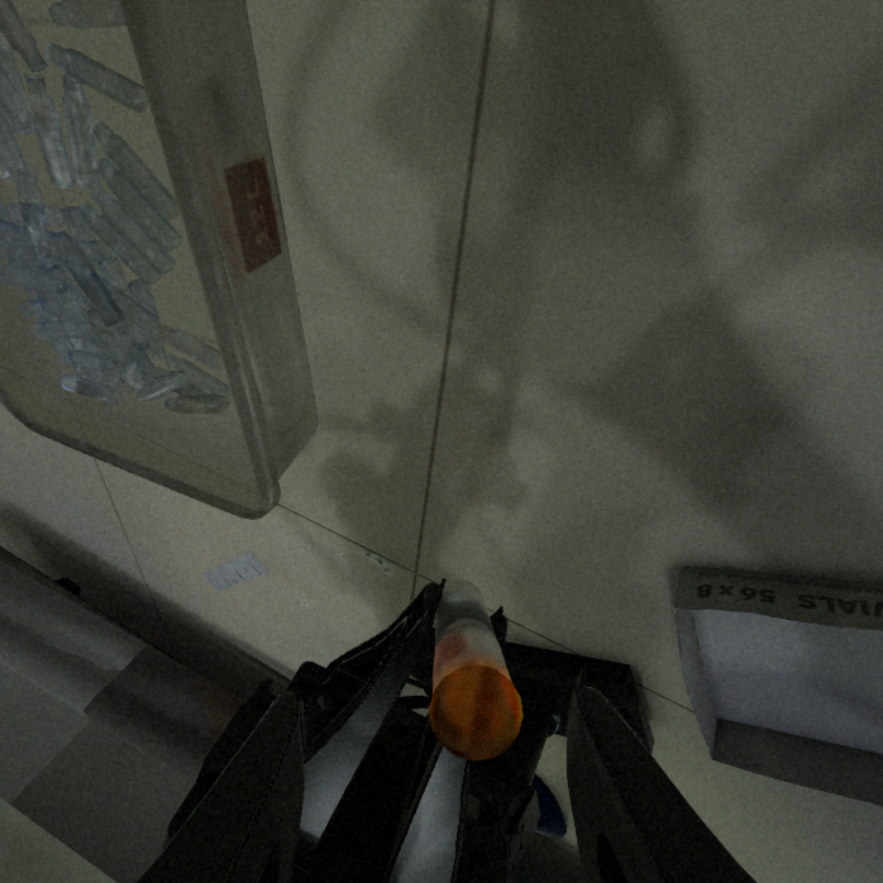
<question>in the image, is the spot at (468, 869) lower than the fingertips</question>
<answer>Yes.</answer>
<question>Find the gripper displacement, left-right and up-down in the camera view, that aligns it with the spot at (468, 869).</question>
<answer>The move is 1.0 cm to the right and 11.6 cm down.</answer>
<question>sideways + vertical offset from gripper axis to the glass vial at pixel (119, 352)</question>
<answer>The sideways and vertical offset from the gripper's axis to the glass vial at pixel (119, 352) is 23.0 cm to the left and 5.2 cm down.</answer>
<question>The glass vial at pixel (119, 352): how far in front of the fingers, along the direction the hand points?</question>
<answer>The glass vial at pixel (119, 352) is 33.2 cm ahead.</answer>
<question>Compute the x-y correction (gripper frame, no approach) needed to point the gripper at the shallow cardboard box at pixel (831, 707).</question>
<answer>To center the shallow cardboard box at pixel (831, 707) on the tool axis, the gripper moves 23.9 cm to the right and 21.8 cm down.</answer>
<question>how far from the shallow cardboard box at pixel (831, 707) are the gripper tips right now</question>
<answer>Roughly 36.5 cm.</answer>
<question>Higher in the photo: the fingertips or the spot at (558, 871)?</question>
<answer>In the photo, the fingertips appear higher than the spot at (558, 871).</answer>
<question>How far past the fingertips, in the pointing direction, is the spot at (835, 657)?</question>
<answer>16.6 cm.</answer>
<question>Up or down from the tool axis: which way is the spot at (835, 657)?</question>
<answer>In the gripper's own frame, pointing straight at the spot at (835, 657) requires the gripper to move down.</answer>
